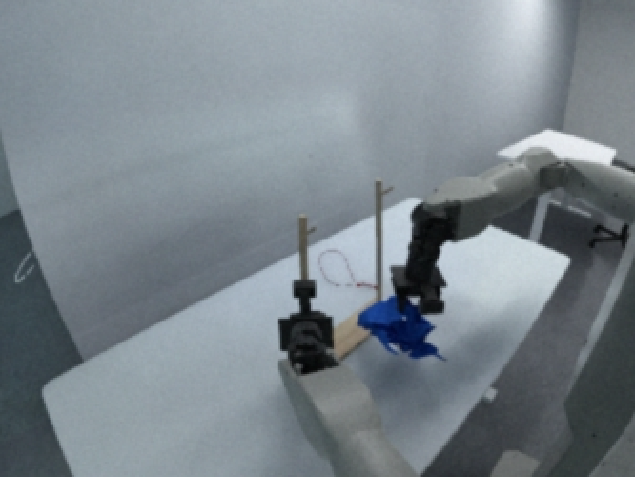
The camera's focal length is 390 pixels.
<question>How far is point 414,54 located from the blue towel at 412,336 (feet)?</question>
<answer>6.1</answer>
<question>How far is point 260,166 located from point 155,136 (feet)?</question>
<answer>1.6</answer>
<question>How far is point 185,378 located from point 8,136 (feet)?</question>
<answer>2.7</answer>
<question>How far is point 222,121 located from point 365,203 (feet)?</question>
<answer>3.5</answer>
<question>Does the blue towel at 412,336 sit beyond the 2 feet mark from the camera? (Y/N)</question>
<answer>Y</answer>
